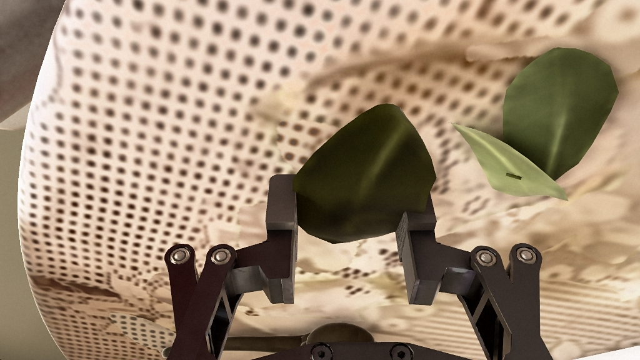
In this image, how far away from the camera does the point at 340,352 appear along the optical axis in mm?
96

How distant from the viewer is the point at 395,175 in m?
0.11

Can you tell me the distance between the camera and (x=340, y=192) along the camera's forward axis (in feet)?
0.41

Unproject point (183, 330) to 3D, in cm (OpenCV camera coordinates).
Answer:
(-3.0, 3.3, 10.3)

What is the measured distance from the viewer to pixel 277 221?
12.4 cm

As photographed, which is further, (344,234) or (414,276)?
(344,234)

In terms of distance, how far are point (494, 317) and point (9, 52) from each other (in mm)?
638

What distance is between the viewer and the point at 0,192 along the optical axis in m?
1.51

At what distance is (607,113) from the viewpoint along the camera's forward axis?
7.05 inches

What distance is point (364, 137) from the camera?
105 millimetres

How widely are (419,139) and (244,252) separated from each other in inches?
2.11

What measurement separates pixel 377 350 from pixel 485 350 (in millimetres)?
36

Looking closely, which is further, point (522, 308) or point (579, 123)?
point (579, 123)

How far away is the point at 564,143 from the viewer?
0.608 ft

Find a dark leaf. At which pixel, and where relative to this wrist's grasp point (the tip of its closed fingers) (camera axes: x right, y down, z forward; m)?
[346,194], offset (-0.001, -0.003, -0.015)

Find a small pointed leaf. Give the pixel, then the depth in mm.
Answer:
(524, 177), 191 mm

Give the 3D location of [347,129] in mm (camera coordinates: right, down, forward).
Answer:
(6, -11, 106)

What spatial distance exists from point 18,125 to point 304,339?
33.48 inches

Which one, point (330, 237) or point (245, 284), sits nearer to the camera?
point (245, 284)
